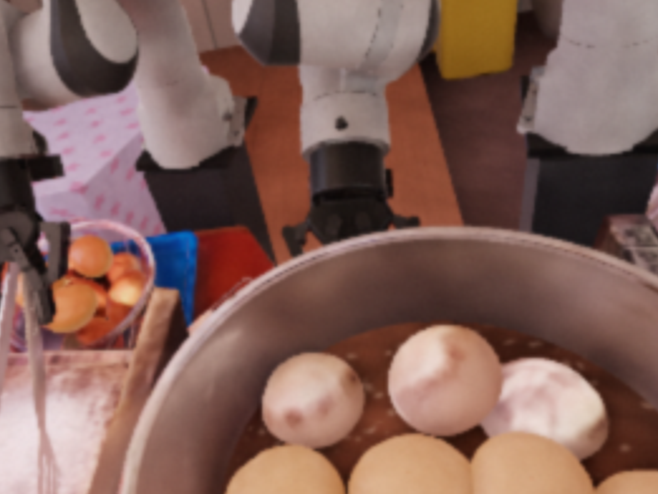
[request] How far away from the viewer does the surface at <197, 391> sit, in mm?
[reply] approximately 405 mm
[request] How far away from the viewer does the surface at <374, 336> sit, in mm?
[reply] approximately 471 mm
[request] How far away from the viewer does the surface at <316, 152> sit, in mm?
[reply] approximately 588 mm
